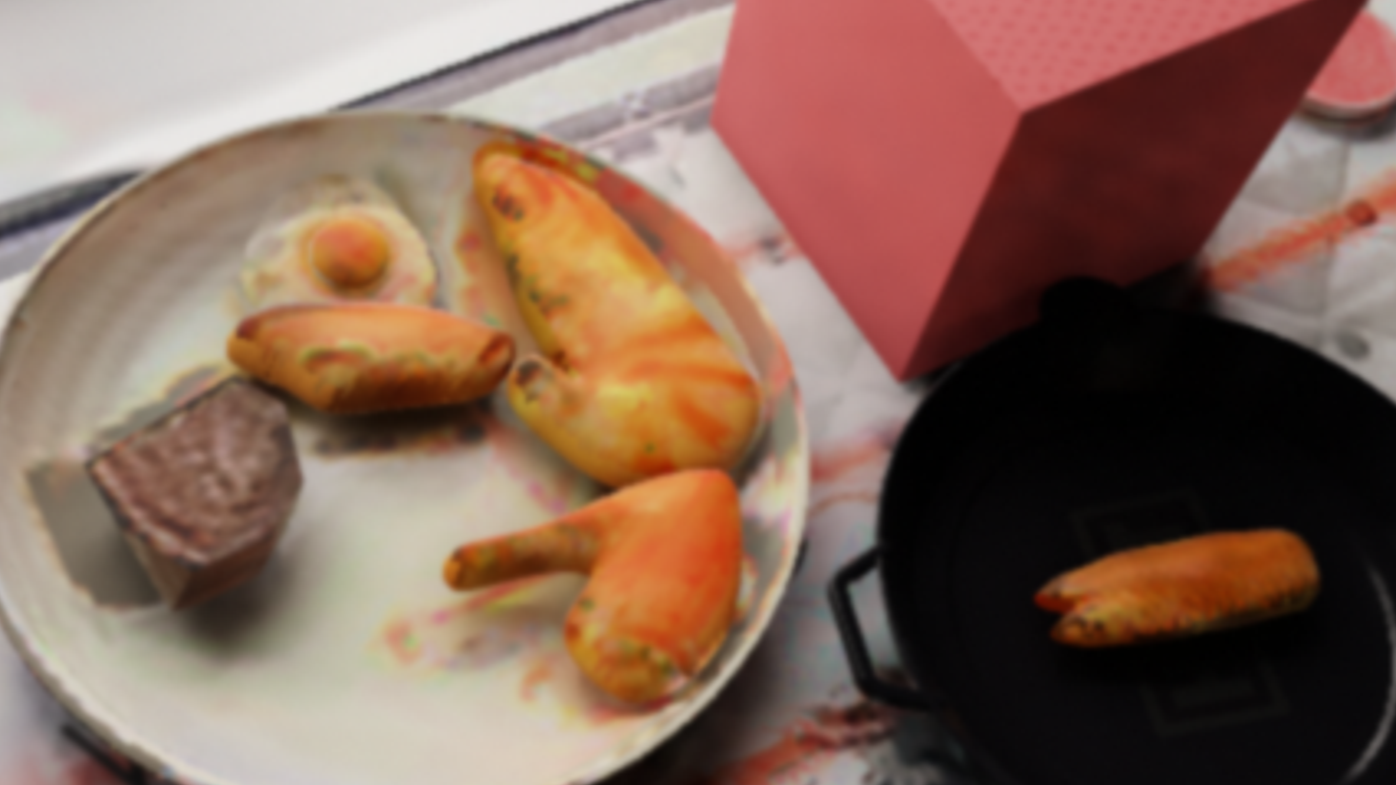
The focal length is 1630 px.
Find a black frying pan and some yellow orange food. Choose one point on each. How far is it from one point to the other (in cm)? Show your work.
Black frying pan: pixel (1325, 694), depth: about 38.2 cm
Yellow orange food: pixel (583, 287), depth: about 39.9 cm
Offset in the image plane: about 19.9 cm
Depth offset = 39.9 - 38.2 = 1.7 cm
Distance = sqrt(offset in the image plane^2 + depth offset^2) = sqrt(19.9^2 + 1.7^2) = 20.0 cm
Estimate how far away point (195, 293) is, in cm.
41.5
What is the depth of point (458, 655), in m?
0.377
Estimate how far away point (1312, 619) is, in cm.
39.1
